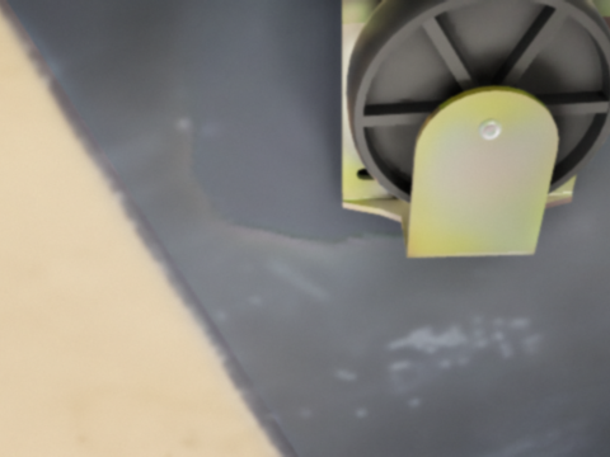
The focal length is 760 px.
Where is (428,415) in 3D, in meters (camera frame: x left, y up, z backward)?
(-0.032, -0.049, -0.198)

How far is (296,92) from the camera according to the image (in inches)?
6.44

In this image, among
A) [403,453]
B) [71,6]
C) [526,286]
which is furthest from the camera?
[403,453]

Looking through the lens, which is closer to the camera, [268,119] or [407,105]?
[407,105]

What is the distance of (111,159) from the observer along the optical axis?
0.170 meters

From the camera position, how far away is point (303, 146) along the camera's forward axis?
0.168m

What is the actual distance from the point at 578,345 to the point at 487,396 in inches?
1.03

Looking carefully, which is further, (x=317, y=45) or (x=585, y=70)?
(x=317, y=45)

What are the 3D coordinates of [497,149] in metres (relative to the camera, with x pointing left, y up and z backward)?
(-0.035, 0.014, -0.138)

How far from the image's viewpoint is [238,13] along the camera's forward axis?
157mm

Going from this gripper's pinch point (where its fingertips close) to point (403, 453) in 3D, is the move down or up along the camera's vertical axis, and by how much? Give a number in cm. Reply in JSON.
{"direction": "down", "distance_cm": 5.5}

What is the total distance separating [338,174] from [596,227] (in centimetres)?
6.1

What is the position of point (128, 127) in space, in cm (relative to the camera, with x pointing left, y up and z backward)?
(3.8, 2.2, -16.7)

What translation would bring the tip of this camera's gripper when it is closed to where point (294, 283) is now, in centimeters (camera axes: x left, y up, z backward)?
(0.1, -0.8, -10.5)

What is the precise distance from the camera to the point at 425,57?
0.442 feet

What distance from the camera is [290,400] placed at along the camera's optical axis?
19.6 centimetres

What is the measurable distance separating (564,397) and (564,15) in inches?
4.23

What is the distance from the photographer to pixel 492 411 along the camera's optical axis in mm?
197

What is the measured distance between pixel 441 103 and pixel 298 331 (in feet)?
0.241

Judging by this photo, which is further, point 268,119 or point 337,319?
point 337,319

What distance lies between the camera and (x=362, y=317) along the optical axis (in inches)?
7.32

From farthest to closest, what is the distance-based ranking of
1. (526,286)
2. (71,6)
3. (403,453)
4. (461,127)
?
(403,453), (526,286), (71,6), (461,127)

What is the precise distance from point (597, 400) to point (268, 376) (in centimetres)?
8.5

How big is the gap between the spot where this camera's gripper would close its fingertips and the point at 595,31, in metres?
0.081

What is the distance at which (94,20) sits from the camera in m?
0.158

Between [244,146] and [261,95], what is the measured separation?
0.48 inches

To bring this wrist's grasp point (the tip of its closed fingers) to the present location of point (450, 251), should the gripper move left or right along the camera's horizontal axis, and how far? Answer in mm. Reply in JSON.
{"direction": "right", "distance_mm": 31}
